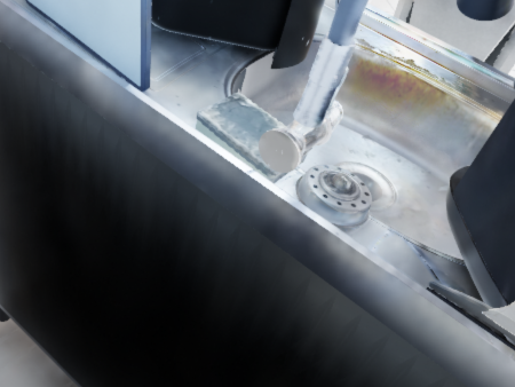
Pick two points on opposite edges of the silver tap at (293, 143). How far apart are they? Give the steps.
True size ≈ 6.7 cm
Edges: (263, 159), (330, 125)
Size in the image = √((330 - 263)² + (159 - 125)²) = 75 px
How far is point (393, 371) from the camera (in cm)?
53.3
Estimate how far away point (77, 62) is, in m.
0.632
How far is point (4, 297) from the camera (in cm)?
115.2
